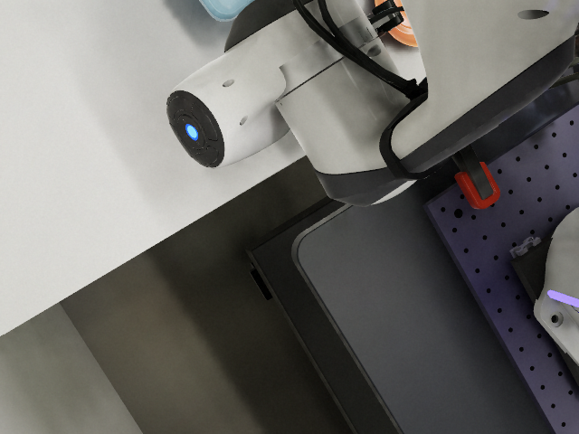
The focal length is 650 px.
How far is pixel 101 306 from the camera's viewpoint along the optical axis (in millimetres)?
1355

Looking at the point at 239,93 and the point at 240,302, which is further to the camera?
the point at 240,302

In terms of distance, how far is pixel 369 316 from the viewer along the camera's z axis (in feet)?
2.201

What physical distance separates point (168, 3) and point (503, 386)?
0.565 meters

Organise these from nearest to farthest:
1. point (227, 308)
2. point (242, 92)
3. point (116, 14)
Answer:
point (242, 92) → point (116, 14) → point (227, 308)

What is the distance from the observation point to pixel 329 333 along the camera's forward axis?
1262 millimetres

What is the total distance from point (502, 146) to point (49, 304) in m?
0.523

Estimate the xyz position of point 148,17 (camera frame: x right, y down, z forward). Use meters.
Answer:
(-0.157, -0.223, 0.724)

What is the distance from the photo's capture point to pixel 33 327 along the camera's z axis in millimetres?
1038

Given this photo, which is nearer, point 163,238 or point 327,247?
point 327,247

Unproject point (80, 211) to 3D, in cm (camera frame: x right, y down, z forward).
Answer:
(-23.0, -0.6, 71.4)

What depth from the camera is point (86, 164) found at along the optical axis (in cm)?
71.4

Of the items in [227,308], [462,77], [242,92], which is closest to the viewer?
[462,77]

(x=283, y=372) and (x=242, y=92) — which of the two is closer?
(x=242, y=92)

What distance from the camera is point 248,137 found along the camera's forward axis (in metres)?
0.512

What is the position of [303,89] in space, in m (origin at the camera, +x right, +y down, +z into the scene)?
(0.010, -0.093, 0.471)

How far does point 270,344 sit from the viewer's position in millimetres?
1438

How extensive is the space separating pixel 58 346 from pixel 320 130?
2.683 ft

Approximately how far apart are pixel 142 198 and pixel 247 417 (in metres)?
0.845

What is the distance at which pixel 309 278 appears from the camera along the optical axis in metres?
0.655

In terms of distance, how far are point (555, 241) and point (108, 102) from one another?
0.501m

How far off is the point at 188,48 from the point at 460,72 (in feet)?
1.553

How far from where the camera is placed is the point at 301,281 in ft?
4.090
